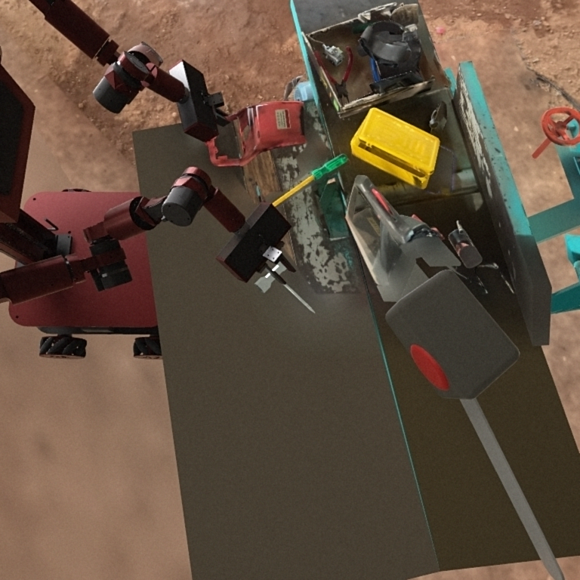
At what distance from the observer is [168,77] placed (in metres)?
0.963

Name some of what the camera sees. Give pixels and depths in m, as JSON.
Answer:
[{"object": "black coiled strap", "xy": [393, 60], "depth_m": 1.206}, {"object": "green screwdriver", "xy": [337, 159], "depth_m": 1.177}, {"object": "red curved cover", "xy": [277, 118], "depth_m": 1.086}, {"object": "black elongated block", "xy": [393, 83], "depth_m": 1.198}, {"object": "yellow plastic box", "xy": [415, 148], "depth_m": 1.143}]

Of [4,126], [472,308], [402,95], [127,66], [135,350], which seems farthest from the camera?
[135,350]

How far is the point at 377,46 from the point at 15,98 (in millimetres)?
868

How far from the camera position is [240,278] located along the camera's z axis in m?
0.997

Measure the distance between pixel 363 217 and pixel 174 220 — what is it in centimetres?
47.5

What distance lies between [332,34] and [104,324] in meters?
1.233

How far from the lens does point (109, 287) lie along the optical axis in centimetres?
106.9

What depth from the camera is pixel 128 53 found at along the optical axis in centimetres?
90.8

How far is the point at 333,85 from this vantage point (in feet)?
4.104

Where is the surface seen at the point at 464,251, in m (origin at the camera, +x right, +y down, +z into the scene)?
(0.376, -0.084, 1.028)

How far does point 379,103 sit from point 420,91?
116 millimetres

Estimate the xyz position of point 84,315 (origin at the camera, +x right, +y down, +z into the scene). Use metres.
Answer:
(-0.761, 0.094, 1.762)

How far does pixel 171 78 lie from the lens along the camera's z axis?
0.974 meters

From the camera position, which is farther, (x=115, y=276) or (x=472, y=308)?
(x=115, y=276)

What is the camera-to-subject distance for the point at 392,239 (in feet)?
3.439

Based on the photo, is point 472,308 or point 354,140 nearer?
point 472,308

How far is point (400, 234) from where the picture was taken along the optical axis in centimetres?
102.8
